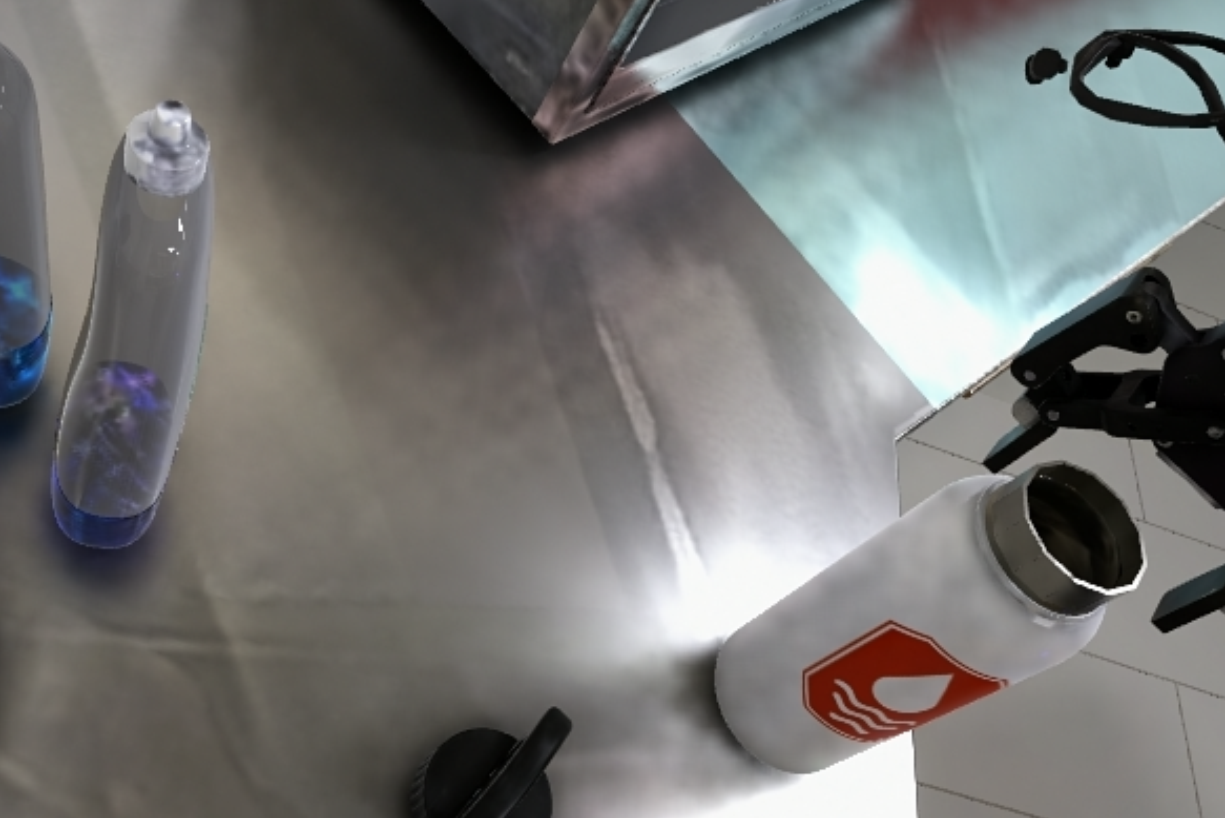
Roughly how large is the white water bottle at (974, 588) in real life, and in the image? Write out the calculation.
True span ≈ 23.7 cm
Edge pixels: (723, 714), (1130, 511)
Span in pixels = sqrt((1130 - 723)^2 + (714 - 511)^2) = 455 px
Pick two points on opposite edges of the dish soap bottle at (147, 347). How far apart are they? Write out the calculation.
True span ≈ 5.2 cm
Edge pixels: (79, 334), (199, 358)
Span in pixels = sqrt((199 - 79)^2 + (358 - 334)^2) = 122 px
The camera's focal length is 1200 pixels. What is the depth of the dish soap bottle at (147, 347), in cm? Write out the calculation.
Distance = focal length * true span / span in pixels = 1200 * 5.2 / 122 = 51.1 cm
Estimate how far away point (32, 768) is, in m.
0.55
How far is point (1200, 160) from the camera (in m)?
1.17
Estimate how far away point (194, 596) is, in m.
0.61
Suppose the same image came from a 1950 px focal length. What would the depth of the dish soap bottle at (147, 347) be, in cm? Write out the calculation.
Distance = focal length * true span / span in pixels = 1950 * 5.2 / 122 = 83.1 cm
